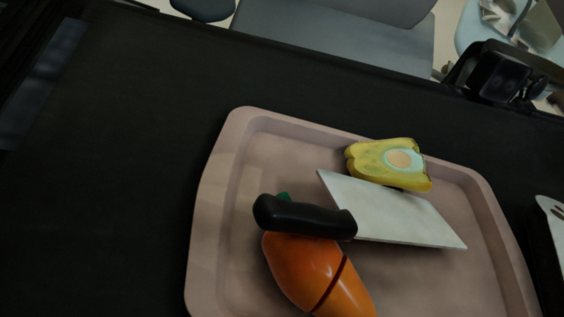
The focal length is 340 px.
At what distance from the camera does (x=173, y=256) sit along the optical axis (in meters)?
0.178

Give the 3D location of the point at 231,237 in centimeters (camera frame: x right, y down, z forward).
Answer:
(-2.9, 4.5, 19.1)

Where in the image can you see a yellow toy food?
(375,166)

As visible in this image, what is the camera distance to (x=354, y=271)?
166 millimetres

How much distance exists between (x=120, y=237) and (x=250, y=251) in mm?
68

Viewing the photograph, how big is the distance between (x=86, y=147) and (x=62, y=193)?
0.032m

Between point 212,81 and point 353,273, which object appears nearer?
point 353,273

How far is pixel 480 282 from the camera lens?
0.226 m

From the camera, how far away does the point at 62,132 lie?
20.2 centimetres

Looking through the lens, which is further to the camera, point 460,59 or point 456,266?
point 460,59

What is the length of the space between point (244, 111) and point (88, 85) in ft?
0.343

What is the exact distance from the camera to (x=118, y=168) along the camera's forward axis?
19.9cm

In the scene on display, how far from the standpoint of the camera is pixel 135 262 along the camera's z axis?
0.171 m

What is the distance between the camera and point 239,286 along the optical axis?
17.6 cm

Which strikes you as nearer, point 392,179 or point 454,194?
point 392,179

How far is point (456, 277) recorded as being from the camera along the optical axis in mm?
223

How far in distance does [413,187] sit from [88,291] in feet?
0.651

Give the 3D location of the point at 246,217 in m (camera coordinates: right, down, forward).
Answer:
(-0.021, 0.035, 0.202)
